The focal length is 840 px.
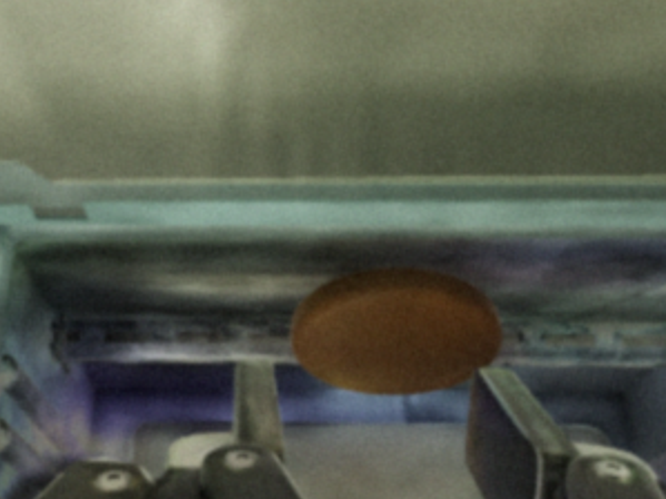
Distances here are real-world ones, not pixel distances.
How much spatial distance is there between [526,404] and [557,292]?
0.495 ft

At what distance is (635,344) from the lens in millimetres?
321

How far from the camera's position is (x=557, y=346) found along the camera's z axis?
31.4 centimetres

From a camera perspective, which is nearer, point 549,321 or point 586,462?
point 586,462

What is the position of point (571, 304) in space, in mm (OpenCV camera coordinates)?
(81, 19, 309)

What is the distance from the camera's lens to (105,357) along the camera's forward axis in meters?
0.301

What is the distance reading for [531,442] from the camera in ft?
0.466

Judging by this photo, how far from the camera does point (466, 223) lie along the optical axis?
242mm

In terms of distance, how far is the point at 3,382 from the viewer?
23.6 cm

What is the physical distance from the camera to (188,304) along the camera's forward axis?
29.8 centimetres

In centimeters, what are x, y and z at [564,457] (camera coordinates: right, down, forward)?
(3.5, 3.2, 13.8)

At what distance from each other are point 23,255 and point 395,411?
0.648 ft

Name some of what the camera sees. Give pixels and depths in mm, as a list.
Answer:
- burger patty (335, 333): 272 mm

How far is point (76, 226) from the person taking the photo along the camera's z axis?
23.7cm

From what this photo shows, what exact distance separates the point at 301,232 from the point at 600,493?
0.139 meters

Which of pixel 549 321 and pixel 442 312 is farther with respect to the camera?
pixel 549 321

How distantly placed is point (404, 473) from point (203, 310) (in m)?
0.124
